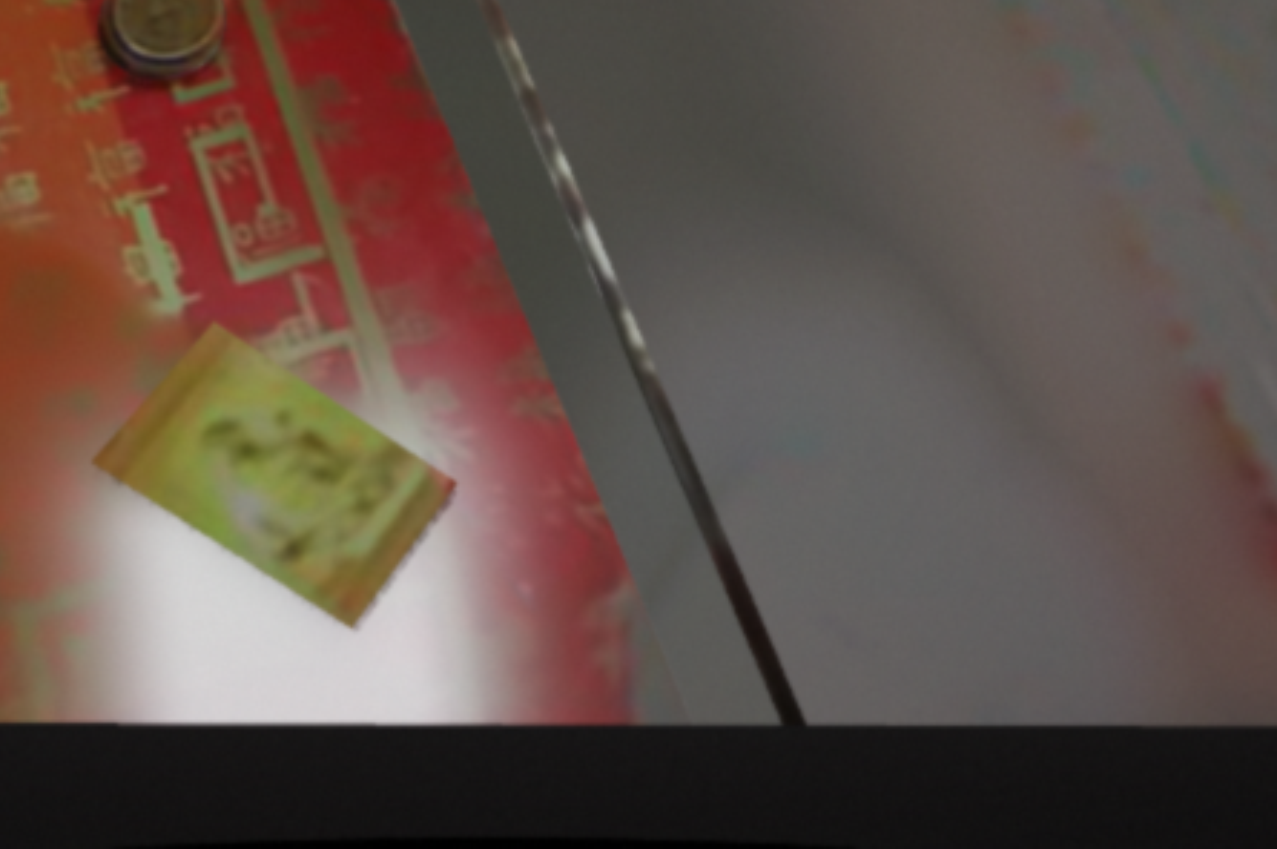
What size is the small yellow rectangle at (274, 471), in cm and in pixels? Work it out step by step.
Real span ≈ 5.5 cm
Endpoints: (152, 391), (404, 557)
Span in pixels = √((404 - 152)² + (557 - 391)²) = 302 px
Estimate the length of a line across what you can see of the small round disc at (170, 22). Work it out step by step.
Real span ≈ 2.5 cm
Endpoints: (98, 22), (225, 22)
Span in pixels = 225 - 98 = 127 px
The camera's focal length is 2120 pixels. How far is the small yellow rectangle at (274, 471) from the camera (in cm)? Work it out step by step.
Distance from the camera = focal length × real span / span in pixels = 2120 × 5.5 / 302 = 38.6 cm
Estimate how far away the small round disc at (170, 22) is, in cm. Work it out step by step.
Distance from the camera = focal length × real span / span in pixels = 2120 × 2.5 / 127 = 41.7 cm
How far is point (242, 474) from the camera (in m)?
0.38
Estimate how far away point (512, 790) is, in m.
0.02
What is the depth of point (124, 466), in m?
0.38
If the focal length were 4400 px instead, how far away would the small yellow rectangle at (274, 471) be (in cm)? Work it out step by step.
Distance from the camera = focal length × real span / span in pixels = 4400 × 5.5 / 302 = 80.1 cm
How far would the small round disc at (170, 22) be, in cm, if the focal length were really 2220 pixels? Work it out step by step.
Distance from the camera = focal length × real span / span in pixels = 2220 × 2.5 / 127 = 43.7 cm
